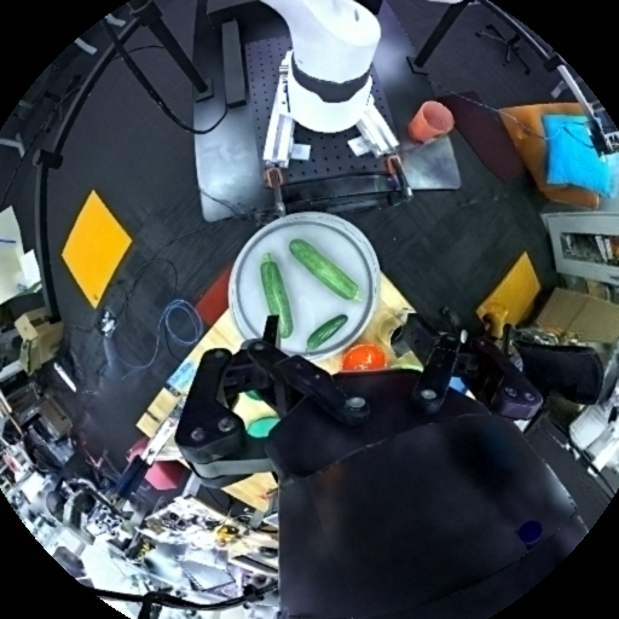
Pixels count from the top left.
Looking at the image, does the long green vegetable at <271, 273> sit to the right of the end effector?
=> No.
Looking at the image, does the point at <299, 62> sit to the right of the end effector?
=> No.
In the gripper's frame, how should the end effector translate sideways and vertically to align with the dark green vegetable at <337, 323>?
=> Right 51 mm; down 165 mm.
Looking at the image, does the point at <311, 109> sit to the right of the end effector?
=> No.
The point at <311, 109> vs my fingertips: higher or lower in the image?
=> Higher.
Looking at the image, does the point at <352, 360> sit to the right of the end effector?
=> Yes.
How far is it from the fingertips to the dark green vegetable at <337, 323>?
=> 368 mm.
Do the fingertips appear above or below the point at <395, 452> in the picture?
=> Above.
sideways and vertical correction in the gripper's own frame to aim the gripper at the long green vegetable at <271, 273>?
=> Left 89 mm; down 53 mm.
